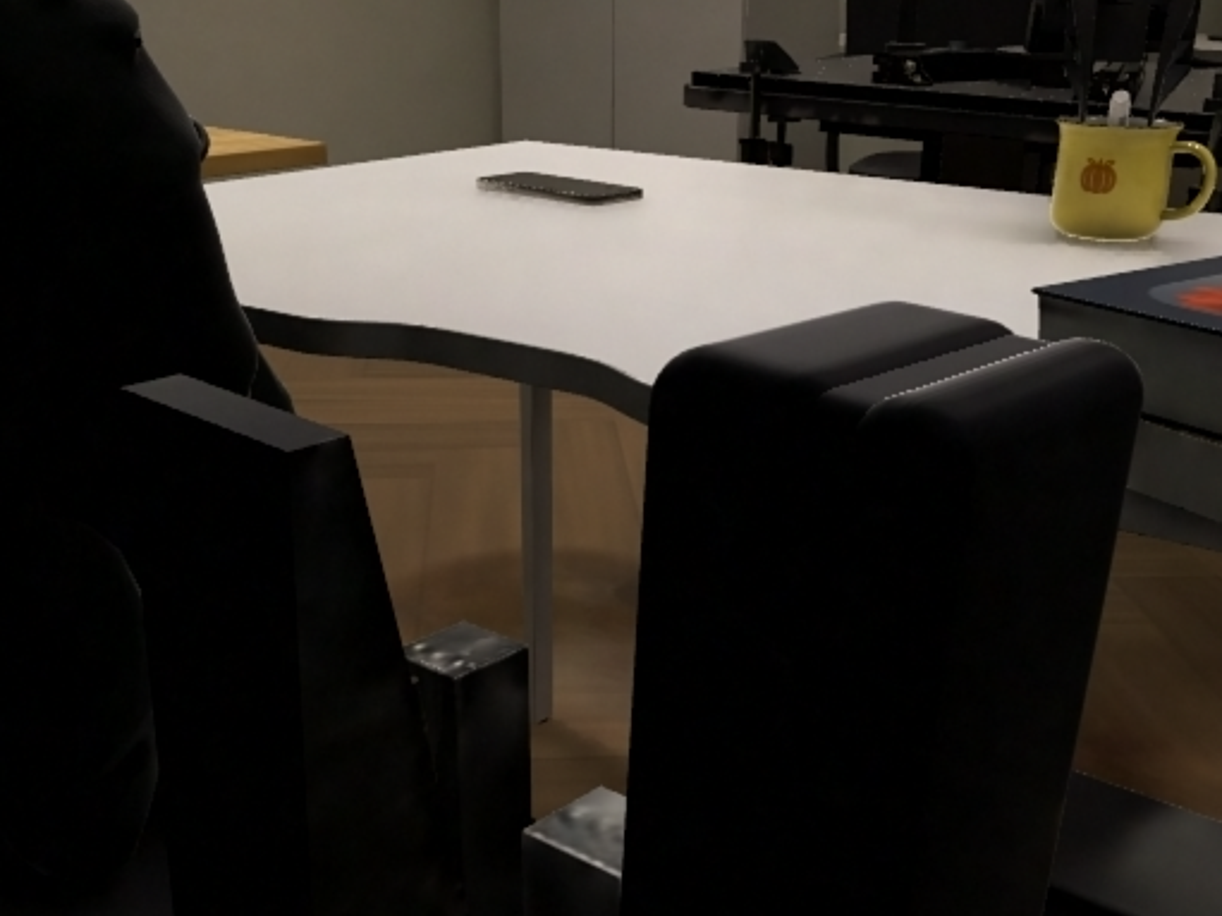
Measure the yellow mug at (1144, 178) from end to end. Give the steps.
Actual size ~ 12.0 cm
Endpoints: (1055, 178), (1217, 178)
Apparent size = 1217 - 1055 = 162 px
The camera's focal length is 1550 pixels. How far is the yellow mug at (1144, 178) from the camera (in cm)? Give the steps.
Distance from the camera = focal length * actual size / apparent size = 1550 * 12.0 / 162 = 114.8 cm
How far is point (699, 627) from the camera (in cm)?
40.2
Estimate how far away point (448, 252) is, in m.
1.134
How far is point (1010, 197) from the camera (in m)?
1.434
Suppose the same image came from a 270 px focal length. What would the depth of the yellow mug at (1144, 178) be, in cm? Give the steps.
Distance from the camera = focal length * actual size / apparent size = 270 * 12.0 / 162 = 20.0 cm
